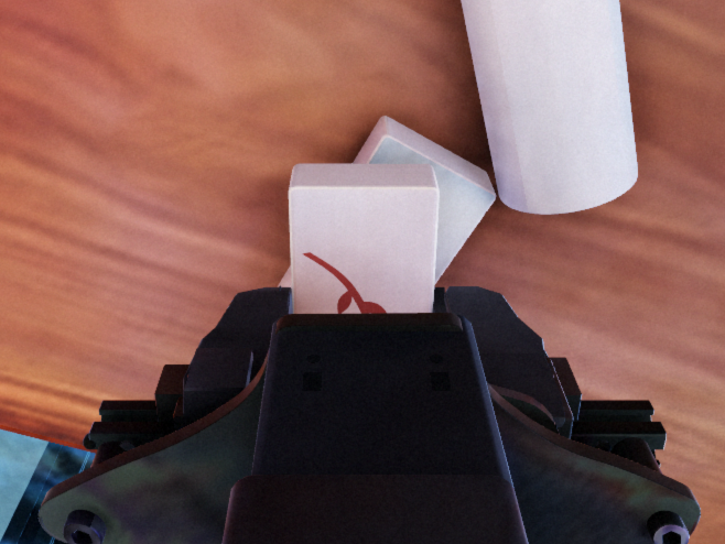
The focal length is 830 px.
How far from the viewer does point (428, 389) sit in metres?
0.103

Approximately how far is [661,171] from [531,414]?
92 mm

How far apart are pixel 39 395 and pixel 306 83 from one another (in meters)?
0.114

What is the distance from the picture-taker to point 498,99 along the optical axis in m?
0.165

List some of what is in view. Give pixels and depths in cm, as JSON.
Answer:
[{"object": "white cylinder block", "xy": [560, 163], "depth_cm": 16.5}]

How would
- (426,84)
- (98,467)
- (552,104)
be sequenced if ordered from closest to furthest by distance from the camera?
(98,467), (552,104), (426,84)

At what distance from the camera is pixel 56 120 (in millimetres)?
189

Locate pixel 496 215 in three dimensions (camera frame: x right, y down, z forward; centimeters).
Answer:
(3.2, -1.4, 20.2)

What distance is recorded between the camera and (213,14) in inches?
7.04

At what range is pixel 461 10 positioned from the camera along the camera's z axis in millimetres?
179

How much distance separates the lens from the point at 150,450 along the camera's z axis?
0.124 meters

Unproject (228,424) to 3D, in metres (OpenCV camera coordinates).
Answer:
(-0.020, 0.022, 0.121)

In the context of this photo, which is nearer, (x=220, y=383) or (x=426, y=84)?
(x=220, y=383)

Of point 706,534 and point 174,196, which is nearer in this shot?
point 174,196

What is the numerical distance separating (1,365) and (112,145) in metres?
0.072

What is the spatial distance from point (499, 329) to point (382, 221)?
0.103 ft

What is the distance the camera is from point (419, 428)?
3.77 inches

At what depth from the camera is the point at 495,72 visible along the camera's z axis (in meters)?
0.162
